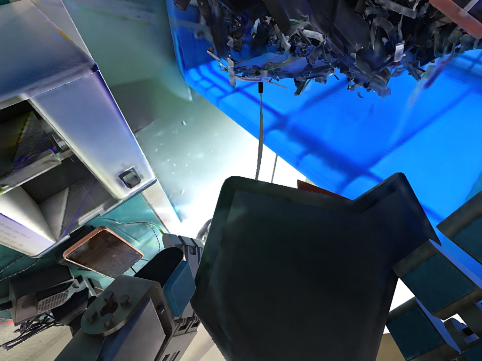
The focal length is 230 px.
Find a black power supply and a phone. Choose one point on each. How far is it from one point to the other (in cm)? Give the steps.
Black power supply: at (37, 294), depth ≈ 37.7 cm
Phone: at (87, 251), depth ≈ 40.9 cm
Gap in the image plane ≈ 8.3 cm
Depth gap = 40.9 − 37.7 = 3.2 cm
Distance = √(gap in the image plane² + depth gap²) = √(8.3² + 3.2²) = 8.9 cm
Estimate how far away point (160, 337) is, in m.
0.10
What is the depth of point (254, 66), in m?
0.25
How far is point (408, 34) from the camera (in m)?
0.27
